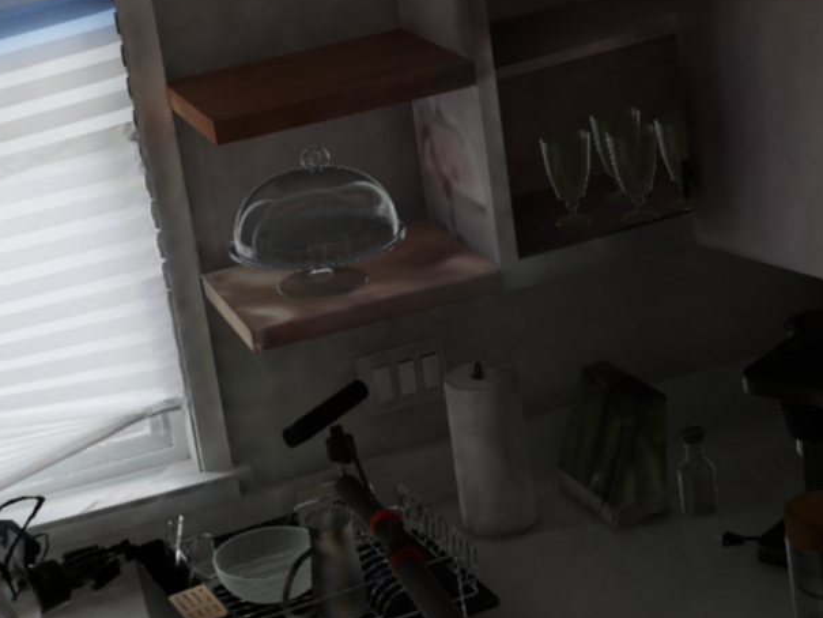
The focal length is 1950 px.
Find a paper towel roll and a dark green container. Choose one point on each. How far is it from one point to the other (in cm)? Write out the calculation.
Paper towel roll: at (497, 415), depth ≈ 333.4 cm
Dark green container: at (591, 466), depth ≈ 342.7 cm
Offset across the image ≈ 20.6 cm
Depth offset = 342.7 − 333.4 = 9.3 cm
Distance = √(offset across the image² + depth offset²) = √(20.6² + 9.3²) = 22.6 cm
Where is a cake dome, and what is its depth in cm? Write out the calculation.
Location: (287, 232)
Edge pixels: (258, 261), (371, 177)
Size in pixels = √((371 − 258)² + (261 − 177)²) = 141 px
True size ≈ 23.3 cm
Depth = focal length × true size ÷ size in pixels = 1950 × 23.3 ÷ 141 = 322.2 cm
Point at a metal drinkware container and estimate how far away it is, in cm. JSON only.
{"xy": [325, 547], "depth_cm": 301.2}
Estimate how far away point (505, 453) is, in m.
3.359
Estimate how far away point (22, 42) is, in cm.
321.7
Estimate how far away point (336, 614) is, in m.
3.039
